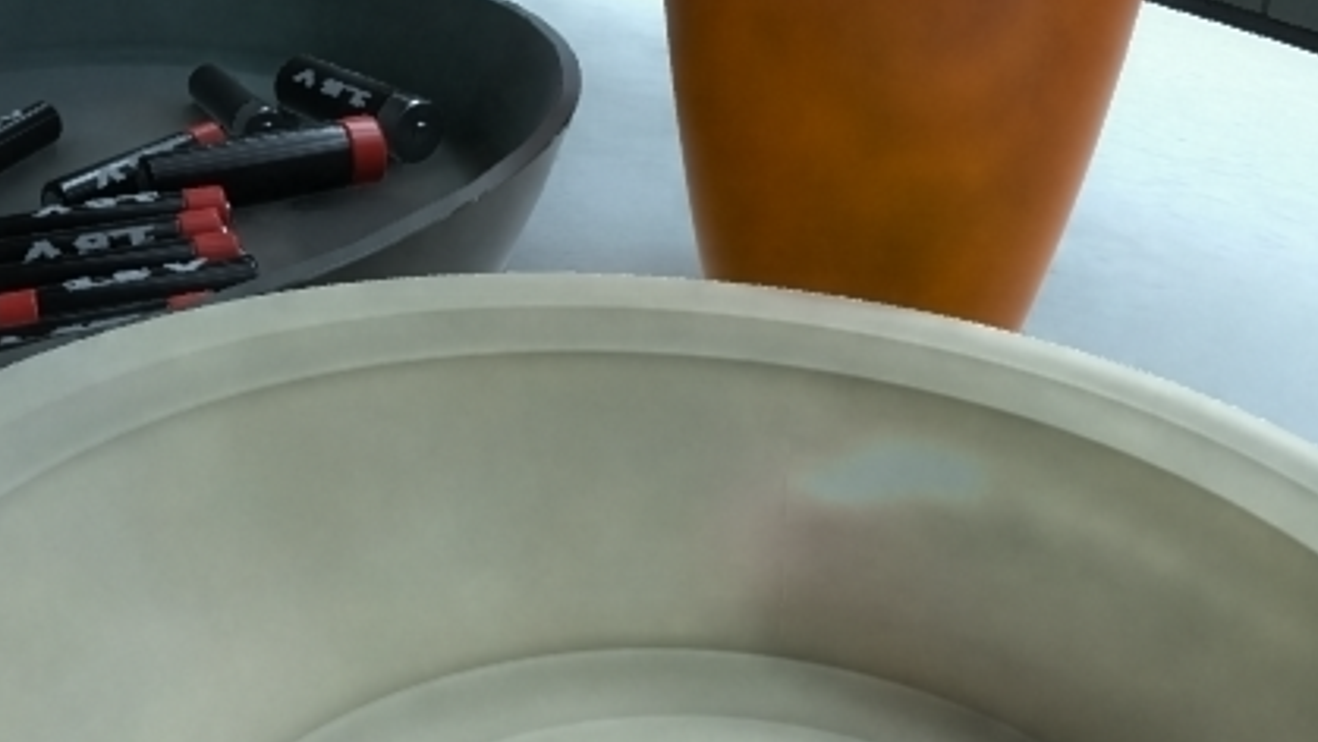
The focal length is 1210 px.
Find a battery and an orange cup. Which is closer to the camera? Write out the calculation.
Battery: at (234, 158), depth ≈ 21.7 cm
Orange cup: at (809, 20), depth ≈ 14.9 cm
Depths: 14.9 < 21.7
Closer to the camera: orange cup
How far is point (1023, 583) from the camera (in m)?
0.115
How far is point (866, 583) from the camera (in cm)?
12.1
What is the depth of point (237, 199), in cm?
21.8
